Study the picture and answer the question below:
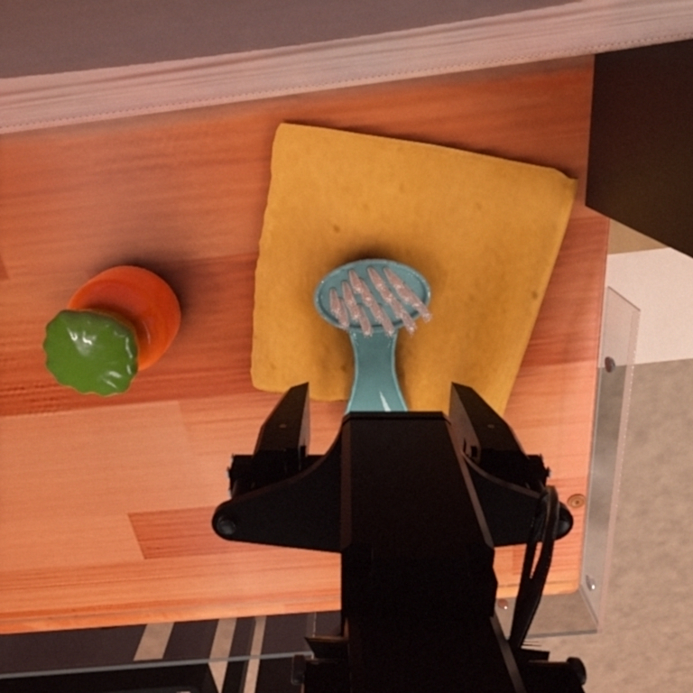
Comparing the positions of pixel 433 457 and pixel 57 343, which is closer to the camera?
pixel 433 457

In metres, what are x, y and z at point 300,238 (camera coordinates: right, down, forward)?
(-0.017, -0.041, 0.206)

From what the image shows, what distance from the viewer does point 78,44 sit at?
4.6 cm

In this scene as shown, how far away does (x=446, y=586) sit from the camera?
0.320ft

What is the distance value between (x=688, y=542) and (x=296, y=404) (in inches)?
38.04

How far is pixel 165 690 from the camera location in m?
0.380

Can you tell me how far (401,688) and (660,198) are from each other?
5.59 inches

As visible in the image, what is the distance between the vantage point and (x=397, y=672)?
88 mm

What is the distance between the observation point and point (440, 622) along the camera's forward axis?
0.323 feet

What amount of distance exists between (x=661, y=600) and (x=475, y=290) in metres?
1.016

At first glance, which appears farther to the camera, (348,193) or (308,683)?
(348,193)

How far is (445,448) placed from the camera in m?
0.127

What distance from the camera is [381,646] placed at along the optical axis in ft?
0.304

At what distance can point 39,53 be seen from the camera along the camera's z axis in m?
0.049

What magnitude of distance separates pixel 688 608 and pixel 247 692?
84.1cm

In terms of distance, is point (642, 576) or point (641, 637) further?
point (641, 637)

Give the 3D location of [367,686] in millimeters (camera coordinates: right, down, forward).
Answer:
(3, 54, 86)
